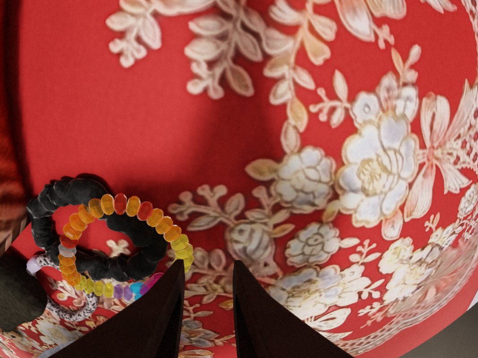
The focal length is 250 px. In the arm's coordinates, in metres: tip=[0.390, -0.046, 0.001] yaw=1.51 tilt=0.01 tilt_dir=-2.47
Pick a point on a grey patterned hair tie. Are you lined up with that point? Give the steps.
Grey patterned hair tie: at (60, 311)
Spot straight below the gripper: (209, 252)
Error right in the picture ≈ -0.109 m
Error up in the picture ≈ -0.069 m
Picture right, in the arm's axes = (cos(yaw), sin(yaw)) = (cos(1.51), sin(1.51)) = (0.061, 0.998)
Picture up, in the arm's axes = (-sin(yaw), cos(yaw)) = (-0.998, 0.061)
Move = error right × picture right + error up × picture up = -0.109 × (0.061, 0.998) + (-0.069) × (-0.998, 0.061) = (0.062, -0.113) m
Target = tip + move = (0.390, -0.046) + (0.062, -0.113) = (0.452, -0.159) m
Distance to move = √(0.062² + (-0.113)²) = 0.129 m
Lined up (within 0.02 m)? 0.129 ≥ 0.02, so no
